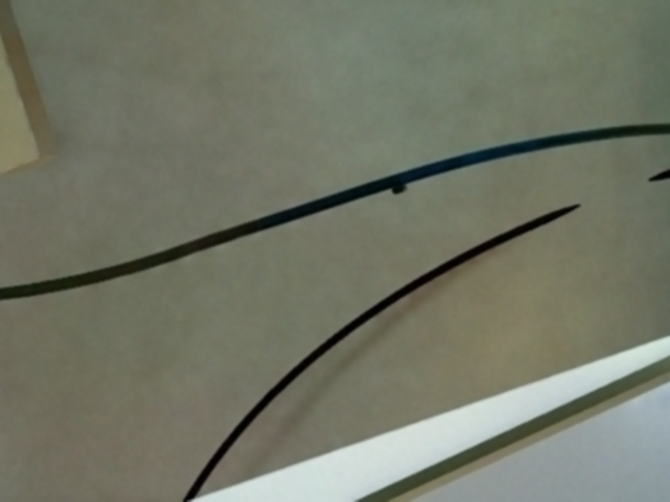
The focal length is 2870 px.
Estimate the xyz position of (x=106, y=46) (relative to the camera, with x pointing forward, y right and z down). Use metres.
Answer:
(2.248, -0.179, -0.160)

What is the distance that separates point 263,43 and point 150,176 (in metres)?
0.140

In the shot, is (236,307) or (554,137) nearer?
(554,137)

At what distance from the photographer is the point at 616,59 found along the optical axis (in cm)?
210.3

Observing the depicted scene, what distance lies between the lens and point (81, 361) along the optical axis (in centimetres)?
226.7

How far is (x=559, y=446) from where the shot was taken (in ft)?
4.534

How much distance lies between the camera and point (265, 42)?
2.200 meters

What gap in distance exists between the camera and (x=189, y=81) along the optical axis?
7.297ft

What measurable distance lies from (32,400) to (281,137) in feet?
0.981

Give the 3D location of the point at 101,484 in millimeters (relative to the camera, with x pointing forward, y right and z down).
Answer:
(2265, -184, 184)

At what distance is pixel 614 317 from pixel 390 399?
18.7 centimetres

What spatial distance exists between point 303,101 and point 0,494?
407 millimetres

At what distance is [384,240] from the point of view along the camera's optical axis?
7.127 ft

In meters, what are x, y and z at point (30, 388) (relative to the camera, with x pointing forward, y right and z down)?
(2.284, -0.242, 0.109)

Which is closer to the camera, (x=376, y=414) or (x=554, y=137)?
(x=554, y=137)

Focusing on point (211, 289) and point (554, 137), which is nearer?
point (554, 137)

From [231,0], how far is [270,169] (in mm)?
134

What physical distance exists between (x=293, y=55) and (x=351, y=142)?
0.268ft

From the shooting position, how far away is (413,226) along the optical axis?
2.164 m

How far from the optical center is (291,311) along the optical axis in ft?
7.224

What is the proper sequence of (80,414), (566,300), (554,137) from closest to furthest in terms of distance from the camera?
1. (554,137)
2. (566,300)
3. (80,414)

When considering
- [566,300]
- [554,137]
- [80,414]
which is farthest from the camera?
[80,414]

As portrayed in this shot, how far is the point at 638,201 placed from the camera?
6.893 ft
